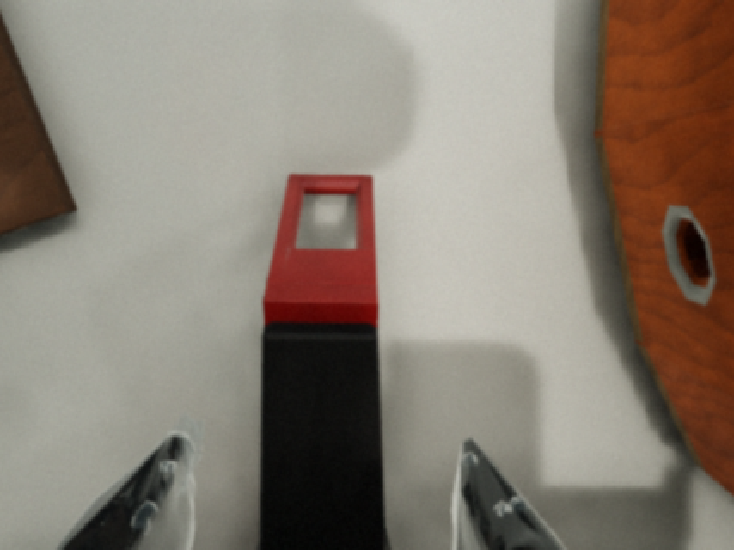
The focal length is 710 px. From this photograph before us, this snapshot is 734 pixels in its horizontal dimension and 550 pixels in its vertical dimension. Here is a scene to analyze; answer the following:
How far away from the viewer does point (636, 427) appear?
144 millimetres

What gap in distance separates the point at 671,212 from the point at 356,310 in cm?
5.1

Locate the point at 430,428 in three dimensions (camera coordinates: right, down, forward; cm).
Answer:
(1.3, 3.1, 14.3)

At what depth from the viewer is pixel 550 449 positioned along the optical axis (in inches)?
5.69

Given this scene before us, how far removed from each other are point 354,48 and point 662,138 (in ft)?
0.191

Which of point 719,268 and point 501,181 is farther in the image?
point 501,181

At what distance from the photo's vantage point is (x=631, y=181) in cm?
12.1

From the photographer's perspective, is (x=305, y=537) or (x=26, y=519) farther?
(x=26, y=519)

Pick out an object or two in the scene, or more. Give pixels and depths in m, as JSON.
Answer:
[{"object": "black flared handle", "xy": [311, 373], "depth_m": 0.101}]

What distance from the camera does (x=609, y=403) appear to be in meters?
0.144

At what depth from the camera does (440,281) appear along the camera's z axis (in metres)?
0.140

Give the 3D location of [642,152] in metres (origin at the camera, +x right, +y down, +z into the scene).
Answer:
(0.044, -0.020, 0.114)

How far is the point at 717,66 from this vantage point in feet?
0.291

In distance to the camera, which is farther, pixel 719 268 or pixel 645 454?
pixel 645 454

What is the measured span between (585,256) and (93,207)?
96 millimetres

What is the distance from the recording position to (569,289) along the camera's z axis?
0.140 metres

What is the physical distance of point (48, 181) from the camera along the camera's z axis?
129 millimetres

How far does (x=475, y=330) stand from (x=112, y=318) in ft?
0.234
